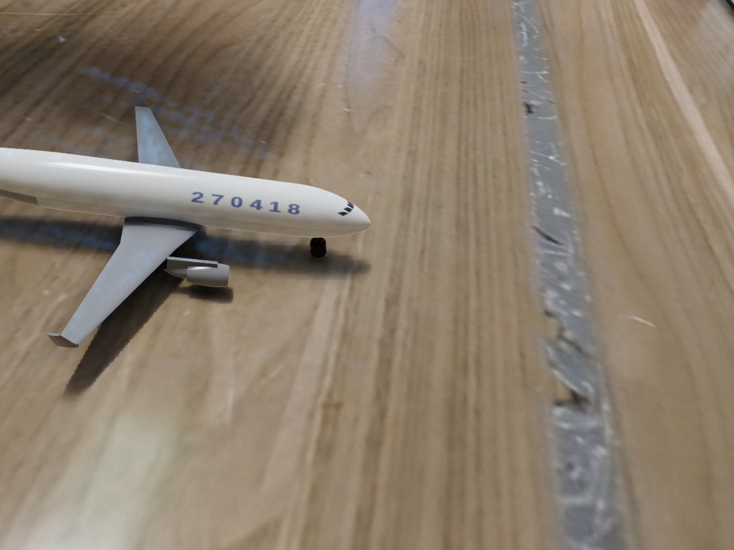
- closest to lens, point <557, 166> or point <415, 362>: Point <415, 362>.
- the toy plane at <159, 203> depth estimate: 204 mm.
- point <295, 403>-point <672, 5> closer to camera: Point <295, 403>.
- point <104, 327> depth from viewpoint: 190 mm.
